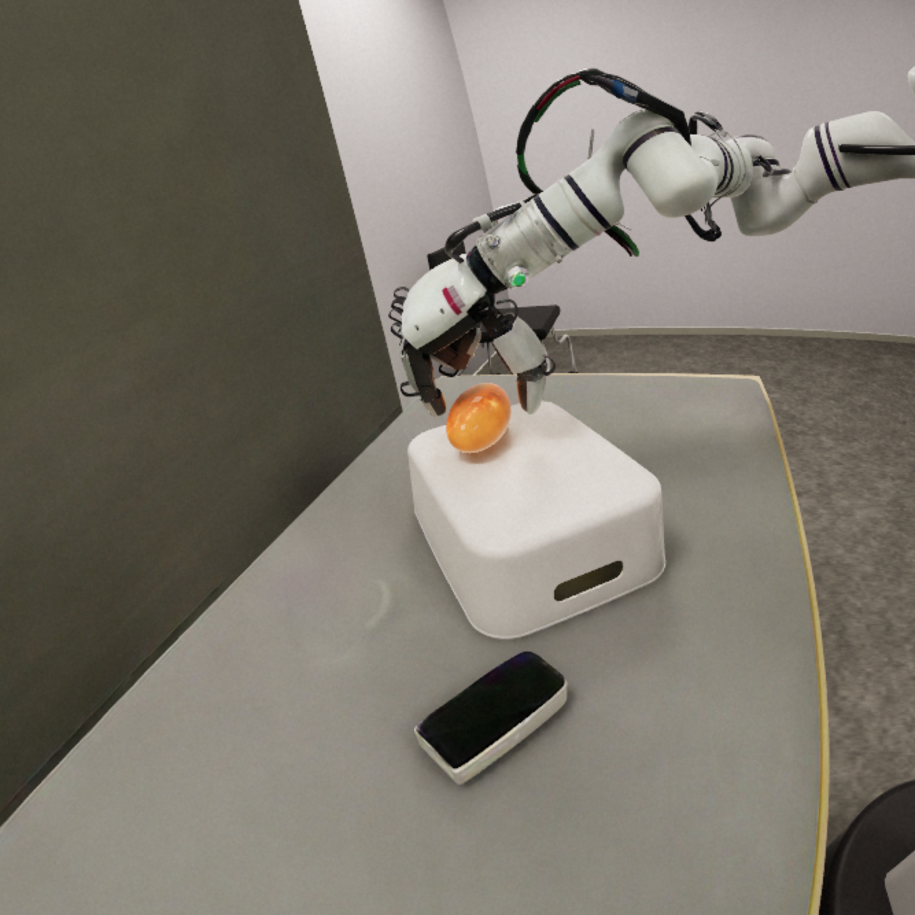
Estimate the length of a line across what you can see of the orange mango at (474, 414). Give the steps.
True span ≈ 6.1 cm
Endpoints: (457, 397), (499, 439)
Span in the image = √((499 − 457)² + (439 − 397)²) = 59 px
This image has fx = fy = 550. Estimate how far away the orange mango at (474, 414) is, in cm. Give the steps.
Distance from the camera = focal length × true span / span in the image = 550 × 6.1 / 59 = 56.9 cm
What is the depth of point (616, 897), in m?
0.236
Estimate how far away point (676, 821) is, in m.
0.266
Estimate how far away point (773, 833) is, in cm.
23.0
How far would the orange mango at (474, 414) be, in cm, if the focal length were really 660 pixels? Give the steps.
Distance from the camera = focal length × true span / span in the image = 660 × 6.1 / 59 = 68.2 cm
